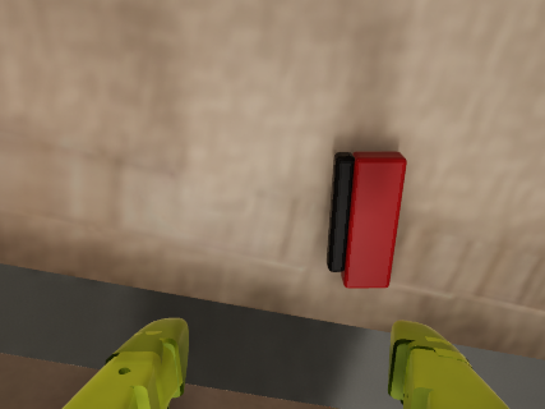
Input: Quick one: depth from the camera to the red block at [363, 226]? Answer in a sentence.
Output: The camera sees the red block at [363, 226] at a depth of 10.7 cm.
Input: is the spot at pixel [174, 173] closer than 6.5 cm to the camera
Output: Nope.
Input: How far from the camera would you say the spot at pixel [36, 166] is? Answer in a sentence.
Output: In camera coordinates, the spot at pixel [36, 166] has a depth of 10.5 cm.
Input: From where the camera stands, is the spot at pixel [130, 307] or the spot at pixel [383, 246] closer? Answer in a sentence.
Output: Checking the spot at pixel [130, 307] against the spot at pixel [383, 246], the one with less depth is the spot at pixel [383, 246].
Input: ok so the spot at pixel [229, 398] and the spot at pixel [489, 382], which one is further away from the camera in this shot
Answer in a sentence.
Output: Measured from the camera, the farther of the spot at pixel [229, 398] and the spot at pixel [489, 382] is the spot at pixel [489, 382].
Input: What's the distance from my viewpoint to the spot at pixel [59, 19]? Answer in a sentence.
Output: The distance from the camera to the spot at pixel [59, 19] comes out to 9.3 cm.
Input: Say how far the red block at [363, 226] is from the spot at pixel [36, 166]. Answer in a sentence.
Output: Taking depth into account, the red block at [363, 226] and the spot at pixel [36, 166] are 7.7 cm apart.
